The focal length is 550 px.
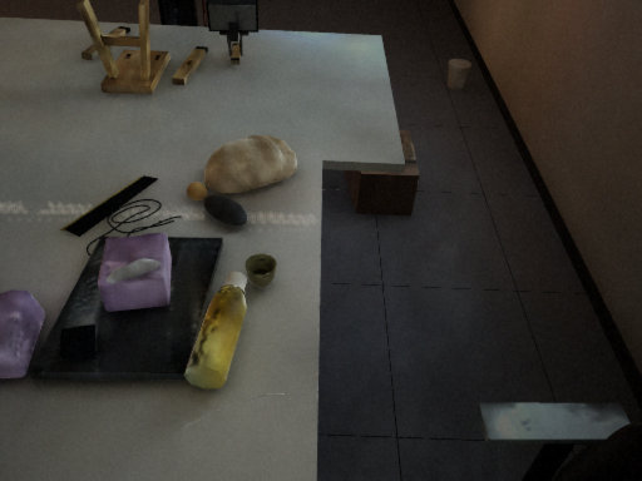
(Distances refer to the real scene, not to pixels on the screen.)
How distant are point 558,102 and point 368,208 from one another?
94.0 cm

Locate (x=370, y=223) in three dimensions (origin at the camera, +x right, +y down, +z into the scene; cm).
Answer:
(20.5, -7.0, 229.1)

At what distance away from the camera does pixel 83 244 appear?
1.035m

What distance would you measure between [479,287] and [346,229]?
1.867 ft

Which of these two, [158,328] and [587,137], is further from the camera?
[587,137]

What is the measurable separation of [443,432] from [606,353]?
665 mm

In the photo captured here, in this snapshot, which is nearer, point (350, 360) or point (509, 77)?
point (350, 360)

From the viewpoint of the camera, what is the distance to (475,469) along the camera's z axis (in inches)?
59.53

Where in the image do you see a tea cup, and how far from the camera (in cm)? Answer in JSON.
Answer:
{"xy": [257, 269], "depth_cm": 98.8}

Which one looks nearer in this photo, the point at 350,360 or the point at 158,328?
the point at 158,328

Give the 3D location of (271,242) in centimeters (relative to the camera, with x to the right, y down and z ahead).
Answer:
(-9.5, 0.4, 106.4)

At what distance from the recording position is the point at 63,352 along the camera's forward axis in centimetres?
80.8

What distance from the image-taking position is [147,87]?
1476mm

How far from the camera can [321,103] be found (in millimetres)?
1499

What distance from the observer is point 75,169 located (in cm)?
121.6

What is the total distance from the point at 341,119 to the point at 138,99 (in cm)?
54.3

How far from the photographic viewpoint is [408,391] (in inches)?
66.49

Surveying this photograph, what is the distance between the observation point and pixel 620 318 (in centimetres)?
182.7
